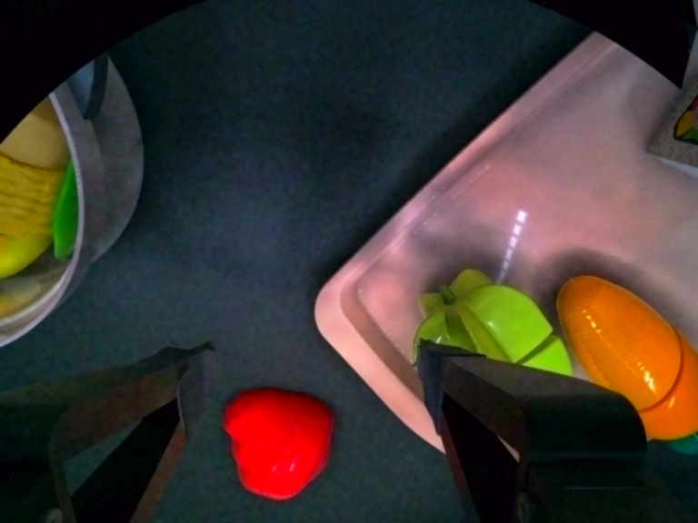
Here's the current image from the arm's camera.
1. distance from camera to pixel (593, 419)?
About 3.0 inches
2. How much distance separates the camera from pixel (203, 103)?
About 6.4 inches
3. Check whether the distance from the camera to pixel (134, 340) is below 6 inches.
No
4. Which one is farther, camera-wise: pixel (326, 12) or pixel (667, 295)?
Pixel (667, 295)
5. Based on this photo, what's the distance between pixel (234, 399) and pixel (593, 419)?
About 6.7 inches
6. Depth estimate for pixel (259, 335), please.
About 7.9 inches
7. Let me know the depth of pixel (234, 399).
About 8.4 inches
